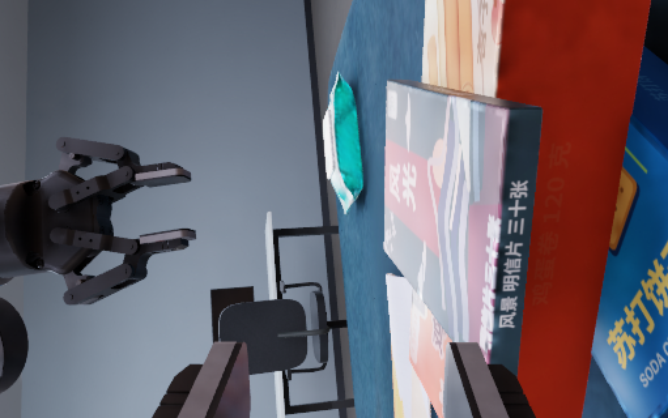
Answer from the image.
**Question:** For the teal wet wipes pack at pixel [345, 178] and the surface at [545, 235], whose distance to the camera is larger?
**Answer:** My answer is the teal wet wipes pack at pixel [345, 178].

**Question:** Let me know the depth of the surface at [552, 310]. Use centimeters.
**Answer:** The camera is 24.4 cm from the surface at [552, 310].

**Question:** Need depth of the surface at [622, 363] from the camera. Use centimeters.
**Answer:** 23.3 cm from the camera.

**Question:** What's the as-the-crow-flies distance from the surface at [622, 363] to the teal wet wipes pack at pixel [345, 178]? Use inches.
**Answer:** They're about 27.7 in apart.

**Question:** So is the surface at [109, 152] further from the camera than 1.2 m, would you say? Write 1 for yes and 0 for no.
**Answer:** 0

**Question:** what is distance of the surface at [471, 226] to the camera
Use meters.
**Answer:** 0.208 m from the camera.

